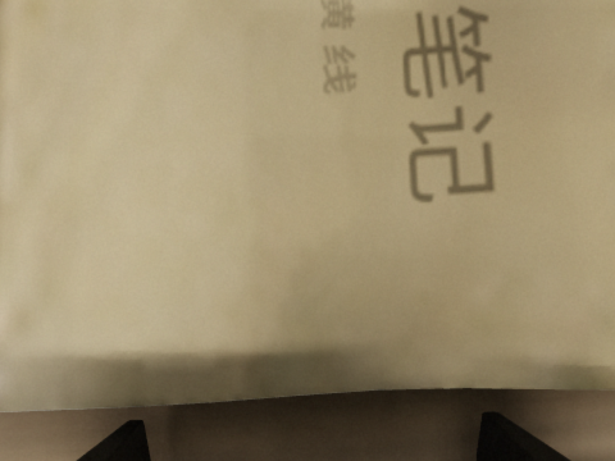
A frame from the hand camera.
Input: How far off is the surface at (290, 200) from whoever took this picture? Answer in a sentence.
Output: Along the camera's viewing axis, the surface at (290, 200) is 99 millimeters out.
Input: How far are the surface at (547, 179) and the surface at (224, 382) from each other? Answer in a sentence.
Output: The real-world distance between the surface at (547, 179) and the surface at (224, 382) is approximately 73 millimeters.
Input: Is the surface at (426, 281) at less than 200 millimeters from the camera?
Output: yes
